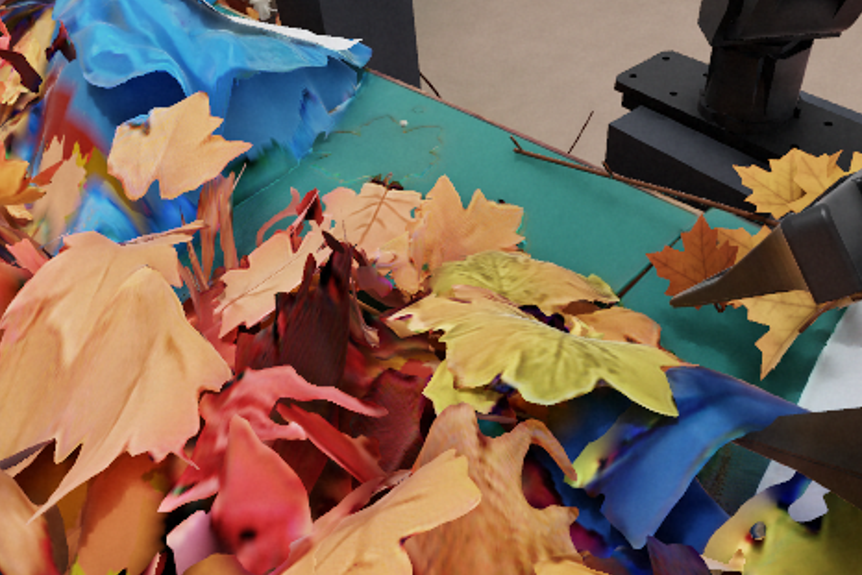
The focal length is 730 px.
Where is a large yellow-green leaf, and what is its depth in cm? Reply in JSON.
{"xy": [513, 348], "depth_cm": 30.8}
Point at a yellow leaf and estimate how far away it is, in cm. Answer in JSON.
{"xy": [535, 278], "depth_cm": 41.2}
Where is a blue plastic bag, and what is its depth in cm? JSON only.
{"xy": [628, 472], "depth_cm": 26.7}
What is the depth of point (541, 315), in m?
0.38
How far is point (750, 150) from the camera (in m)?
0.52
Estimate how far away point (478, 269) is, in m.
0.42
